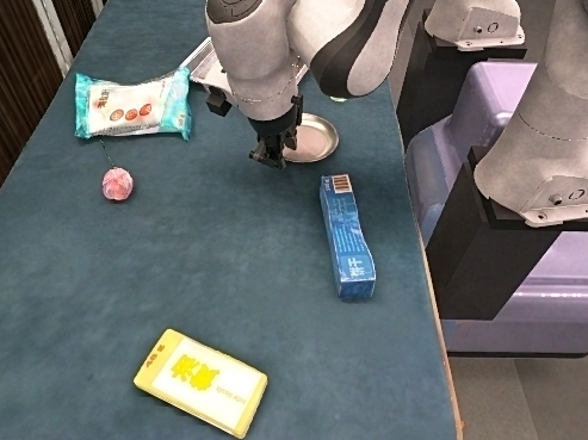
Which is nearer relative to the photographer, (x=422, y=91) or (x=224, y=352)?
(x=224, y=352)

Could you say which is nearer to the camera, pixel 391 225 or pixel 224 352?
pixel 224 352

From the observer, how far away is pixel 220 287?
660mm

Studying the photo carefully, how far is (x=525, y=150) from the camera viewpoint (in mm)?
687

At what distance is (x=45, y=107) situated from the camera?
107.7cm

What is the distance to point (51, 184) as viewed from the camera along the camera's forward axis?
2.545 feet

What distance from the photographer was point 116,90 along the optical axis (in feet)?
2.903

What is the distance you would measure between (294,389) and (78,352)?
0.280 m

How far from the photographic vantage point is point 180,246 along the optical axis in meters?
0.704

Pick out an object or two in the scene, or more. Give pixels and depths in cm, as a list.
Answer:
- blue cookie box [344, 251]: 65.2 cm
- pink artificial flower [118, 183]: 72.9 cm
- yellow box [222, 385]: 55.3 cm

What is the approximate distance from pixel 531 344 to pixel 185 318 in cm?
93.8

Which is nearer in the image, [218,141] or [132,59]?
[218,141]

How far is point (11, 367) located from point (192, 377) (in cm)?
23.1

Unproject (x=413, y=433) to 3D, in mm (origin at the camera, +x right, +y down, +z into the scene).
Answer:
(140, 251, 544)

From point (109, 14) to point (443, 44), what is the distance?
788 millimetres

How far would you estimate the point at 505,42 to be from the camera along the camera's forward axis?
1.065 meters

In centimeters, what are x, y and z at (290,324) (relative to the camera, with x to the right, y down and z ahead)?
(-0.5, 14.2, 62.8)

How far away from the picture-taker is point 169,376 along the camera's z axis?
1.830 ft
